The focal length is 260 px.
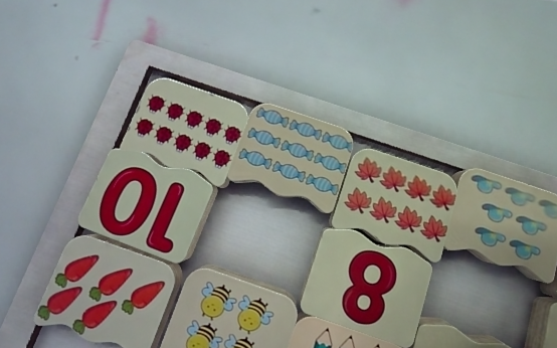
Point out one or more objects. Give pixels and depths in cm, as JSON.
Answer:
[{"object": "picture tile", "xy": [193, 131], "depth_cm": 8.5}, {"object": "number tile", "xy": [387, 291], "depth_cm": 7.5}]

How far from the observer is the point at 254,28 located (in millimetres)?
99

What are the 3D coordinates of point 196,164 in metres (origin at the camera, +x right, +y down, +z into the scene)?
(-0.026, -0.003, 0.083)

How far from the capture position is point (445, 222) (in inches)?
3.04

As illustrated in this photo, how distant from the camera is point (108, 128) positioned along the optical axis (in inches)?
3.56

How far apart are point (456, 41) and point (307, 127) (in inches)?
2.72

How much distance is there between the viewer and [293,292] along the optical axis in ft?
0.272

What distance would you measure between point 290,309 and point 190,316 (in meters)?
0.029

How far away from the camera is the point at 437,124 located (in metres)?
0.091

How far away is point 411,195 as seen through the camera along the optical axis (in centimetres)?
7.9

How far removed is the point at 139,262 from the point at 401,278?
3.14 inches

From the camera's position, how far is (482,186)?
0.078 metres

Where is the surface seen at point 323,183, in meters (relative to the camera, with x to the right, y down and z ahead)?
(0.014, 0.003, 0.081)

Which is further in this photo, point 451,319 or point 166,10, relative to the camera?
point 166,10

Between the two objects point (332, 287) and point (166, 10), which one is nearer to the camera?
point (332, 287)

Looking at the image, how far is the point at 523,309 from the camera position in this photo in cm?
7.8
